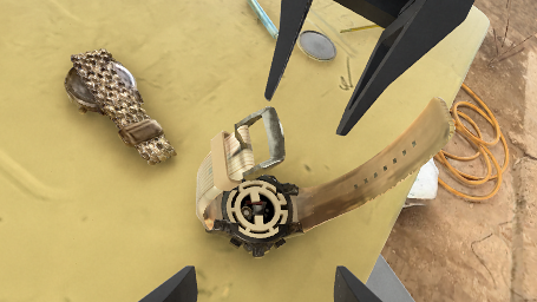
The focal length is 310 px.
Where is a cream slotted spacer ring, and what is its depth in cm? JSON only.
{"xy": [230, 210], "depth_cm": 16.9}
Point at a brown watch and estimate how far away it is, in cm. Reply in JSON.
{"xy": [90, 86], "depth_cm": 17.2}
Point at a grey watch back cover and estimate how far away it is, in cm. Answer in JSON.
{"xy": [319, 43], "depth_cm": 27.9}
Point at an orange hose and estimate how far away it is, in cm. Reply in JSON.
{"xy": [475, 181], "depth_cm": 127.9}
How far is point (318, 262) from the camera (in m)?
0.183
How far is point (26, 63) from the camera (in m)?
0.181
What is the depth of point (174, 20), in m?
0.235
